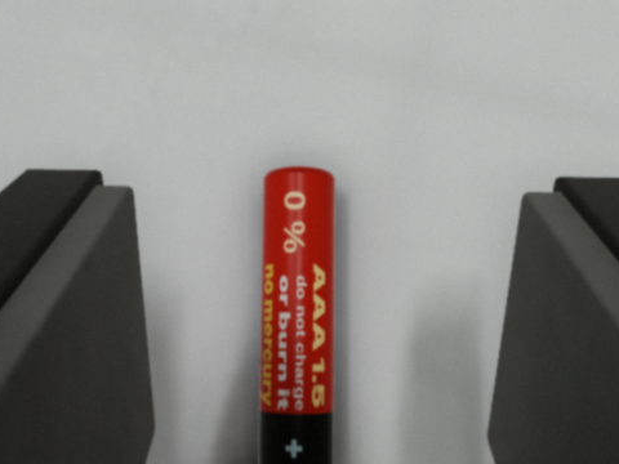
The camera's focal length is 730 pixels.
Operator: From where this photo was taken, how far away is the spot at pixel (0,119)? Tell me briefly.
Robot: 11.1 cm from the camera.
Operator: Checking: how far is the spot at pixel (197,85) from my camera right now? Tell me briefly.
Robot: Somewhere near 11.2 cm.
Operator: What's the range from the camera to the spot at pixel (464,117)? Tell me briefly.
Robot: 11.1 cm from the camera.
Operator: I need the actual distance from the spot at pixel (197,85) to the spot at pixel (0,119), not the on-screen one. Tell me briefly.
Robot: 3.1 cm
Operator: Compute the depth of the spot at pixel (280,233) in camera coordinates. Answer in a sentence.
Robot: It's roughly 9.9 cm from the lens.
